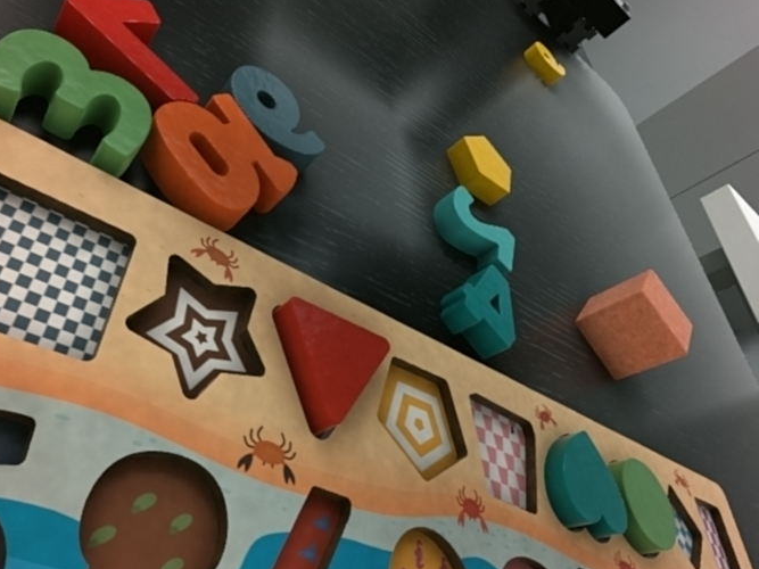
depth of the orange cube
(a) 42 cm (b) 27 cm

b

Any idea how wide the orange cube is?
(a) 3 cm (b) 5 cm

b

